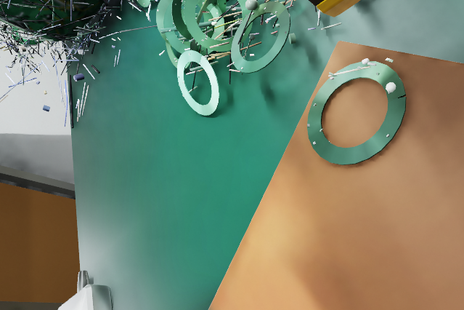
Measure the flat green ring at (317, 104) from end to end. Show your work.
Actual size ≈ 6.7 cm
Edges: (328, 161), (384, 64)
Size in pixels = √((384 - 328)² + (161 - 64)²) = 112 px
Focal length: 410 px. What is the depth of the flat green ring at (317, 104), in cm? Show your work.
Distance = focal length × actual size / size in pixels = 410 × 6.7 / 112 = 24.5 cm
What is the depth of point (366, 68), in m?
0.254
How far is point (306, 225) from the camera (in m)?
0.257
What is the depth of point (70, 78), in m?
0.679
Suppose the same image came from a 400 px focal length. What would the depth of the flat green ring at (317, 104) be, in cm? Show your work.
Distance = focal length × actual size / size in pixels = 400 × 6.7 / 112 = 23.9 cm
